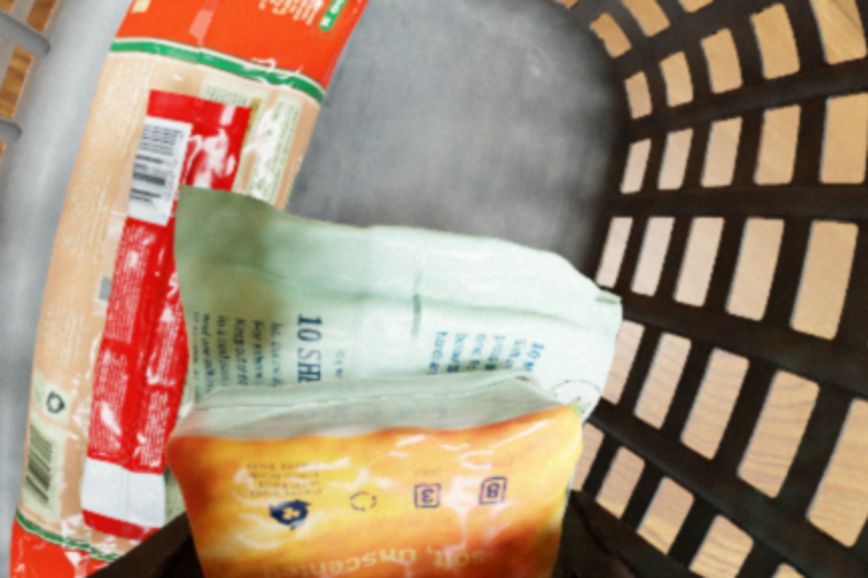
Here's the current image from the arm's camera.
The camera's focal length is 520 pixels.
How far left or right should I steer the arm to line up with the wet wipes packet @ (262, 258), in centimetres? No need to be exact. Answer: 2 to the left
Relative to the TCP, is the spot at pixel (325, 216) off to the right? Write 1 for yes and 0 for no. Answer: 0
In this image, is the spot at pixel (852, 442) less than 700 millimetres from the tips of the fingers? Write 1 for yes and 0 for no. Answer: 1
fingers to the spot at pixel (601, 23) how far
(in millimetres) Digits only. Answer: 246
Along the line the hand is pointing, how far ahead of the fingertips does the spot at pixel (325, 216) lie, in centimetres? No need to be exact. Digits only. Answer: 12
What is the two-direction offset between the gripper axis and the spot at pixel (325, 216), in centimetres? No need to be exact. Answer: 2 to the left, 4 up
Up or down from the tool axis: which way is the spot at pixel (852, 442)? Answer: down
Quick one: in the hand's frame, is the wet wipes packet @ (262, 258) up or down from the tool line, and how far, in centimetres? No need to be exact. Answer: 5 up
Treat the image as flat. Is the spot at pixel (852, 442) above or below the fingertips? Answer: above
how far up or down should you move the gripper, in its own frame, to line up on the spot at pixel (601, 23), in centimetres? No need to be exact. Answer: 13 up
